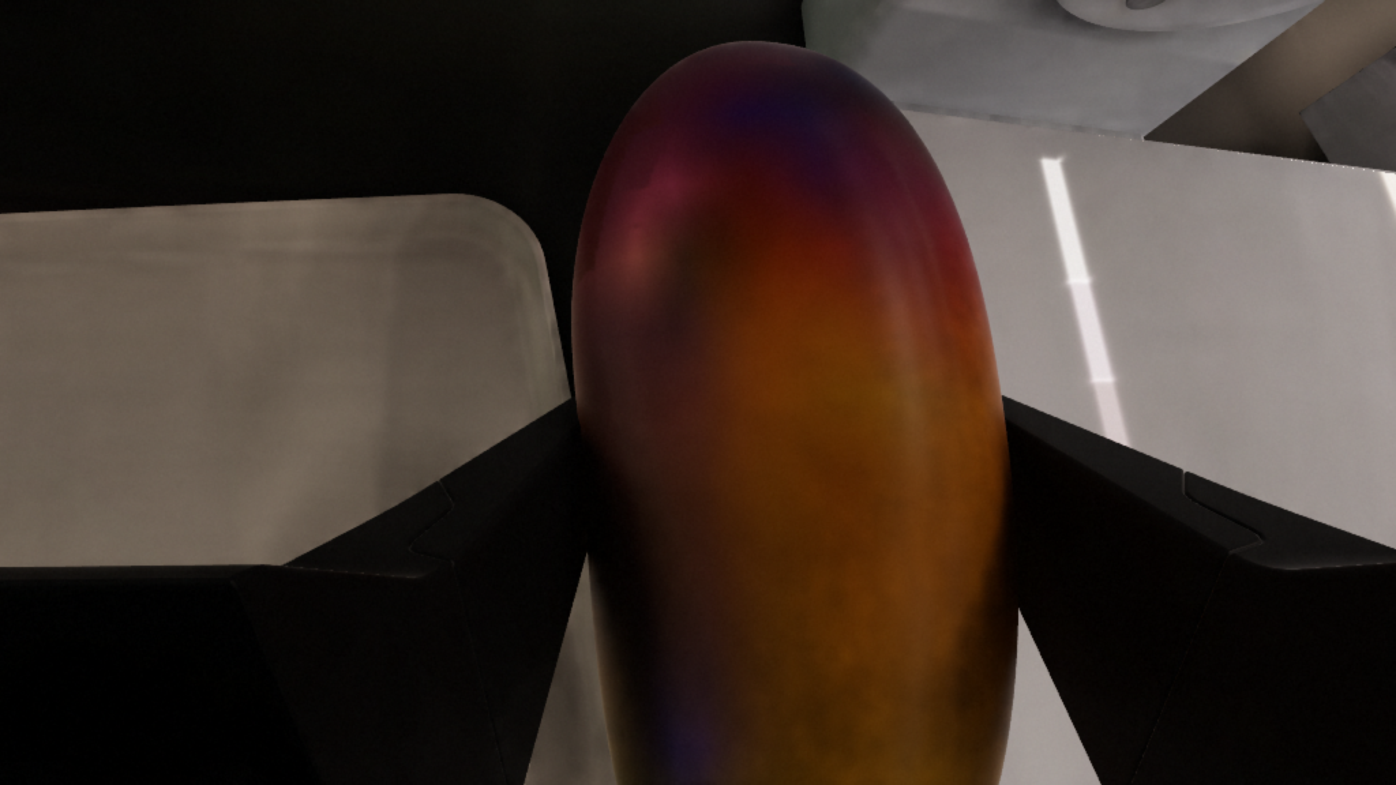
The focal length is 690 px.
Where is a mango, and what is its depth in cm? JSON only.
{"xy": [742, 455], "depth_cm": 8.0}
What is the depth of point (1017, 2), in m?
0.277
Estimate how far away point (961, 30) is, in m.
0.290
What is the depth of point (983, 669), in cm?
7.7
